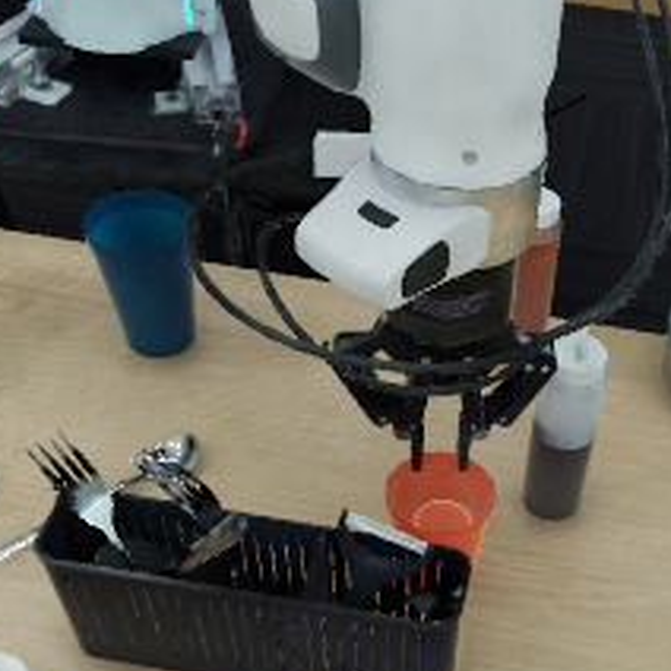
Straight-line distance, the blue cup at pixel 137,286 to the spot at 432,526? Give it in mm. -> Around 310 mm.
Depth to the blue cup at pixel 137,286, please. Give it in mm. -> Around 895 mm.
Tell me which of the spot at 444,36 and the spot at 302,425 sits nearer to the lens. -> The spot at 444,36.
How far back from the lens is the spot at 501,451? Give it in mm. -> Around 862 mm.
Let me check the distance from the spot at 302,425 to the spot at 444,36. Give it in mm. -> Around 460 mm.
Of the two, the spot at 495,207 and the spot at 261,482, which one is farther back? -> The spot at 261,482.
